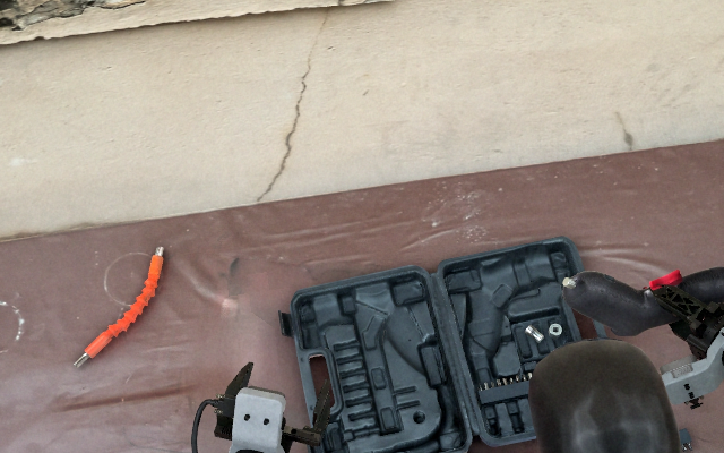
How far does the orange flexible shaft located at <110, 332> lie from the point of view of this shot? 1.49m
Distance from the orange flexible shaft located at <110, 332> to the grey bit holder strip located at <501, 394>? 0.50m
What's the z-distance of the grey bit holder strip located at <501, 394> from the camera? 1.43m
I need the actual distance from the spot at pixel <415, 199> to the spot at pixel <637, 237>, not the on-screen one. 0.30m
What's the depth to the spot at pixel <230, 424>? 1.25m
